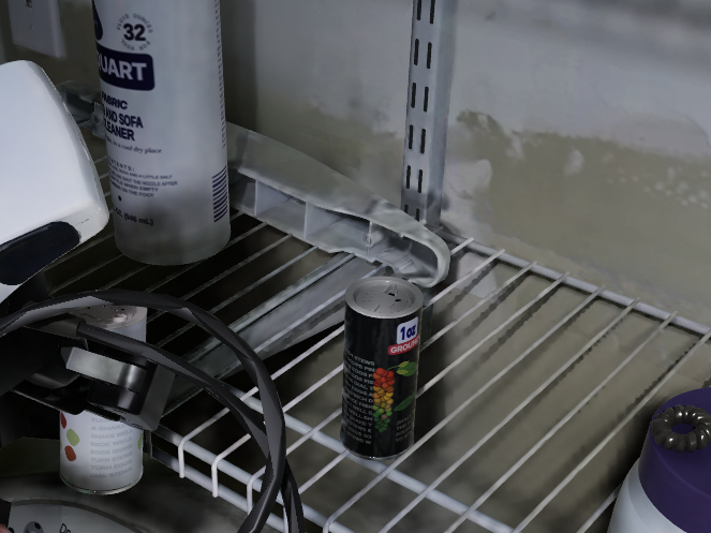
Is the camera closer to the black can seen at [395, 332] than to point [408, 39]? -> yes
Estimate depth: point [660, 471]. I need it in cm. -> 50.5 cm
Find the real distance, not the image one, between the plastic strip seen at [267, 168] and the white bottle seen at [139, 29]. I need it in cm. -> 17.8 cm
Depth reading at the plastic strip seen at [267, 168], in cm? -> 86.9 cm
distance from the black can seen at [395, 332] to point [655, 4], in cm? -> 28.6 cm
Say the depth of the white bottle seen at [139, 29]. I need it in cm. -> 72.0 cm
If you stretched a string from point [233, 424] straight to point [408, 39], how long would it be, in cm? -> 46.5 cm
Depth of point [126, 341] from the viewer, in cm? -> 38.6 cm
